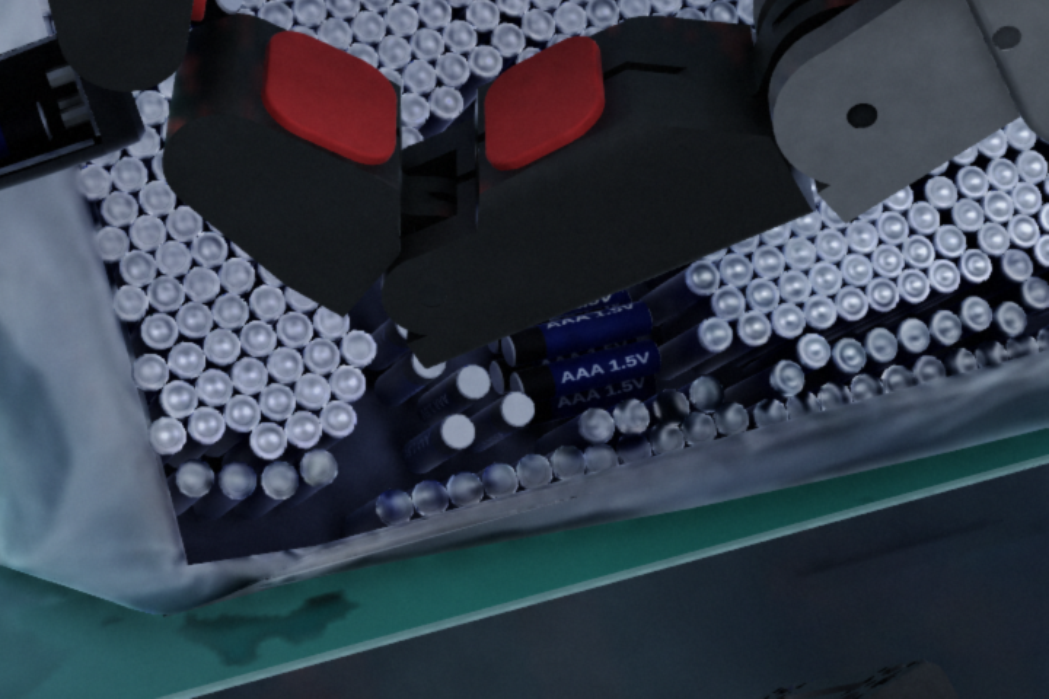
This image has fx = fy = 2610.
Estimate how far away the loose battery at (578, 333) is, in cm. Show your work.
Real size ≈ 4.5 cm
Edges: (502, 351), (650, 316)
Size in pixels = √((650 − 502)² + (351 − 316)²) = 152 px
Distance from the camera = focal length × real size / size in pixels = 2610 × 4.5 / 152 = 77.3 cm
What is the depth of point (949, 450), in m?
0.756
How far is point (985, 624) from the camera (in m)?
1.578
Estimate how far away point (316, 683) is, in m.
1.483
